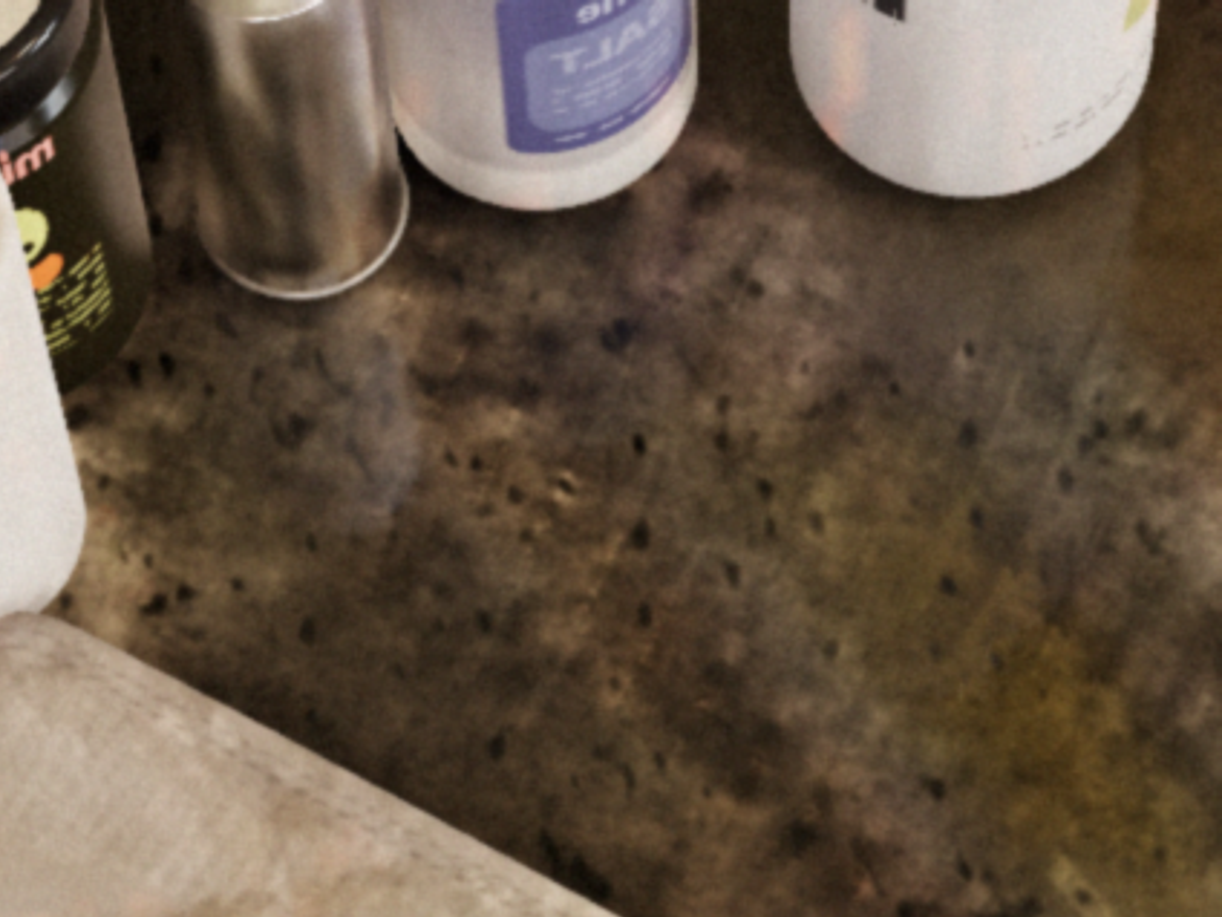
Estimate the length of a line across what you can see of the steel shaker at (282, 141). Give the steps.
True size ≈ 2.9 cm
Edge pixels: (190, 156), (394, 125)
Apparent size = √((394 − 190)² + (156 − 125)²) = 206 px
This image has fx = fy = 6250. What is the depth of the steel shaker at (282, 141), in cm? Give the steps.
Distance = focal length × true size / apparent size = 6250 × 2.9 / 206 = 88.0 cm
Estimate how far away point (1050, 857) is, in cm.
84.3
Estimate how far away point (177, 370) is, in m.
0.886
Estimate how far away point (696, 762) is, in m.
0.854
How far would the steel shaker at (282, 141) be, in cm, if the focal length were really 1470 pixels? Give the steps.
Distance = focal length × true size / apparent size = 1470 × 2.9 / 206 = 20.7 cm
